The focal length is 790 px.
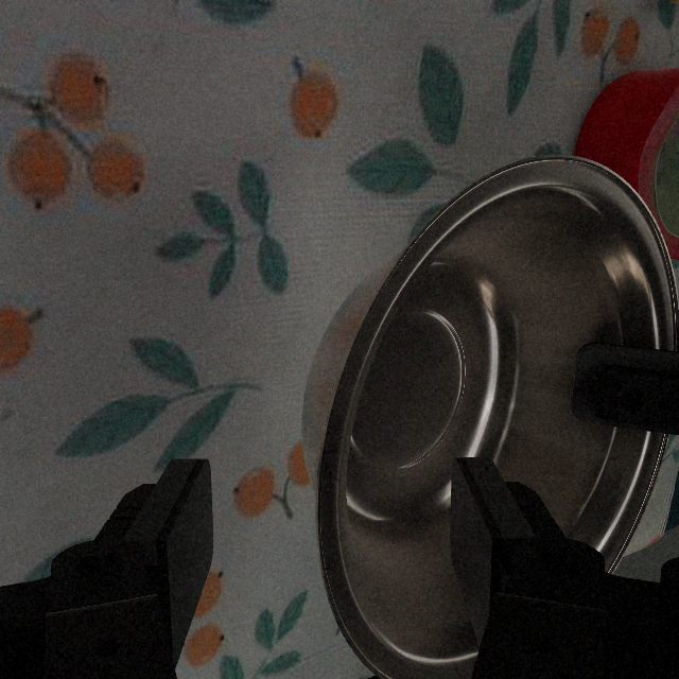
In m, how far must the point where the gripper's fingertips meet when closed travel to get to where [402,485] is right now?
0.081

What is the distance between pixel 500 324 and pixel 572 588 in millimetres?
142

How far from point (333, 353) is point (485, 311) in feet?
0.238

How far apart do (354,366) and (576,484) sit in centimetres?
11.2

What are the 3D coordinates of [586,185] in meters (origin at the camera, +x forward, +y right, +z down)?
(0.184, 0.057, -0.036)

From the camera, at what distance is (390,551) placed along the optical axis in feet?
0.707

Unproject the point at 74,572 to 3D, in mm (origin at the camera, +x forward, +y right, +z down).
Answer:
(105, -35, 31)

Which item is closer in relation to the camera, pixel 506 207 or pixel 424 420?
pixel 506 207

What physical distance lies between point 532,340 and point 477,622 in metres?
0.124

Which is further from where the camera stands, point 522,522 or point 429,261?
point 429,261

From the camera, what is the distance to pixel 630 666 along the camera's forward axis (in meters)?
0.103

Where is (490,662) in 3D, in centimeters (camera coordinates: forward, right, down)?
(7.8, 1.5, 3.2)

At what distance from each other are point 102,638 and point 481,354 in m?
0.173

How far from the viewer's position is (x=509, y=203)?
17.1 centimetres

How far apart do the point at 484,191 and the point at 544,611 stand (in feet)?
0.319

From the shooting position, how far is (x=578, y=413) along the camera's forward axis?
224 millimetres

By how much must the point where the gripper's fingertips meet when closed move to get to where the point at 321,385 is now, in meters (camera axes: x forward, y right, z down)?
(0.028, -0.002, -0.023)

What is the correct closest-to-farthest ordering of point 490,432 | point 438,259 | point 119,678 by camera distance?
point 119,678 < point 438,259 < point 490,432

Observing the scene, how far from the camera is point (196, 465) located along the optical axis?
146 mm

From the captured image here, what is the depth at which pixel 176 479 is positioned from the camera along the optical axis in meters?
0.139

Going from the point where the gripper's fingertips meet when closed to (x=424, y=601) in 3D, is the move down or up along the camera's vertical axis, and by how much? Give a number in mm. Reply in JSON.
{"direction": "down", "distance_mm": 33}

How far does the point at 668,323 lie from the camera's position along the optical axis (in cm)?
22.1

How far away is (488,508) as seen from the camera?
127mm

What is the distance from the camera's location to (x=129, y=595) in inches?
3.92

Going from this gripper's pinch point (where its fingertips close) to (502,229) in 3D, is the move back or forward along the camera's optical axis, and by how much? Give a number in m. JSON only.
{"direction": "forward", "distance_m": 0.048}

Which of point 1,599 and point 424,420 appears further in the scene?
point 424,420

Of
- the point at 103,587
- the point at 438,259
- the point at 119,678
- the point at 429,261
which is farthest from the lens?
the point at 438,259
